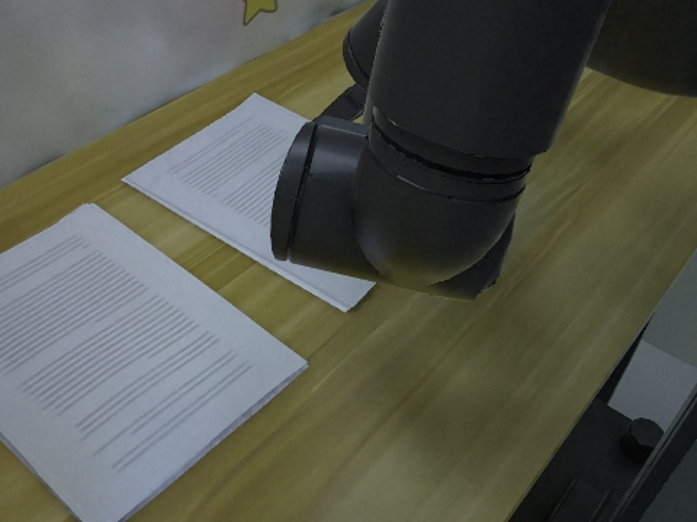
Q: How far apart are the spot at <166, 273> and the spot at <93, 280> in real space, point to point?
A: 6.5 cm.
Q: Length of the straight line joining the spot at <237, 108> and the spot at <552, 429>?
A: 53.3 cm.
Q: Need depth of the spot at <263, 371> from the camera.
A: 63.1 cm.
